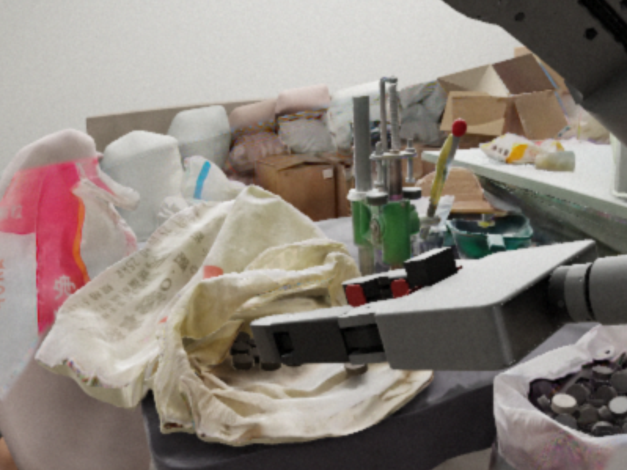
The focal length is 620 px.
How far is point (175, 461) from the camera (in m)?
0.698
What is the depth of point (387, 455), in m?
0.810
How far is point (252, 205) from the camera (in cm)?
112.8
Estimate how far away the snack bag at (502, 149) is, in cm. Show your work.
True size ≈ 15.9 cm
Edge pixels: (479, 149), (542, 149)
Size in the image = 542 - 479 = 63 px
Distance = focal length · true size / size in the image = 620 · 15.9 / 63 = 156.5 cm
